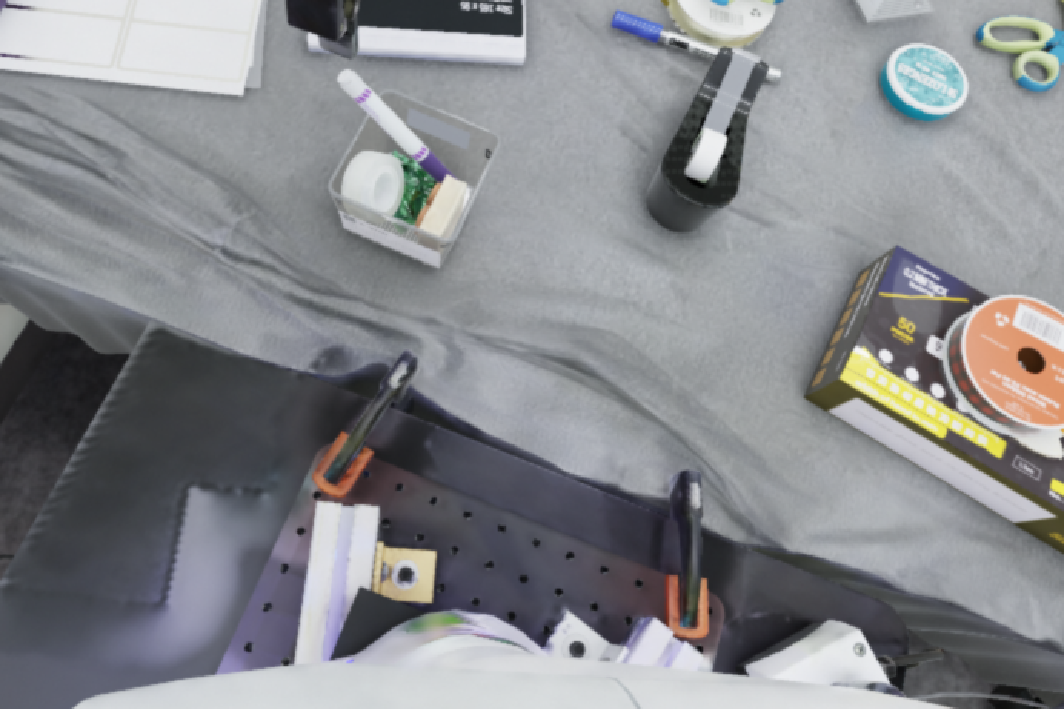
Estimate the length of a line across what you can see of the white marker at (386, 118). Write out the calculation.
True size ~ 9.3 cm
Edges: (341, 73), (425, 157)
Size in the image = sqrt((425 - 341)**2 + (157 - 73)**2) = 119 px
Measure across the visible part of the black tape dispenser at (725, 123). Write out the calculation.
True size ~ 16.3 cm
Edges: (672, 230), (759, 56)
Size in the image = sqrt((759 - 672)**2 + (230 - 56)**2) = 195 px
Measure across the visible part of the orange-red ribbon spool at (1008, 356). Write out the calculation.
True size ~ 10.1 cm
Edges: (1008, 295), (1008, 435)
Size in the image = 435 - 295 = 140 px
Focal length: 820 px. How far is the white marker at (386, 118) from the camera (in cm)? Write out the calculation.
Distance from the camera = focal length * true size / size in the image = 820 * 9.3 / 119 = 64.1 cm
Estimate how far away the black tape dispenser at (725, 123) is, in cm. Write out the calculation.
Distance from the camera = focal length * true size / size in the image = 820 * 16.3 / 195 = 68.5 cm
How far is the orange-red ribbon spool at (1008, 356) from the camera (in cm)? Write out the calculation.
Distance from the camera = focal length * true size / size in the image = 820 * 10.1 / 140 = 59.2 cm
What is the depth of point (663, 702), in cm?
16.4
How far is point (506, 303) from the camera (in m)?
0.652
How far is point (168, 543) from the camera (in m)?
0.557
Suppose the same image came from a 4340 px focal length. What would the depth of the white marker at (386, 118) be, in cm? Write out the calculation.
Distance from the camera = focal length * true size / size in the image = 4340 * 9.3 / 119 = 339.2 cm
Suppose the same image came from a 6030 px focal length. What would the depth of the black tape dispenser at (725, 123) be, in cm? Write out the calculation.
Distance from the camera = focal length * true size / size in the image = 6030 * 16.3 / 195 = 504.0 cm
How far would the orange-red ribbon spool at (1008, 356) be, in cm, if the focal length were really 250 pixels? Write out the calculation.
Distance from the camera = focal length * true size / size in the image = 250 * 10.1 / 140 = 18.0 cm
